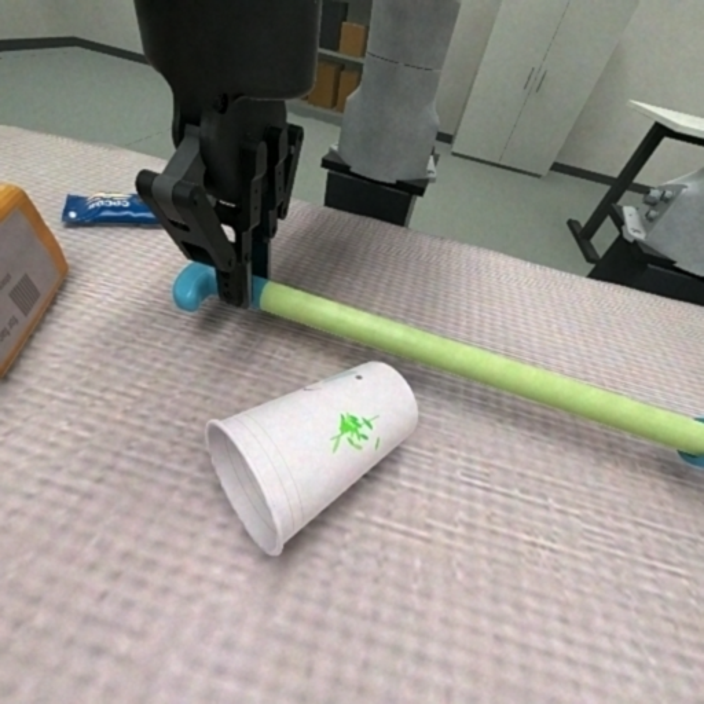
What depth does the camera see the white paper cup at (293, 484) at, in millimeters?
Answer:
143
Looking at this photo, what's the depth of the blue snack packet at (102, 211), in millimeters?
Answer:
333
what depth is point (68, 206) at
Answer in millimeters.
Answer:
341
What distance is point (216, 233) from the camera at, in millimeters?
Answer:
170
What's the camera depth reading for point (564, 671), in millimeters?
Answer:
160
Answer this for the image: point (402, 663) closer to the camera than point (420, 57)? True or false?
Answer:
True
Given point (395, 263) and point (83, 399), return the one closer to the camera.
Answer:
point (83, 399)
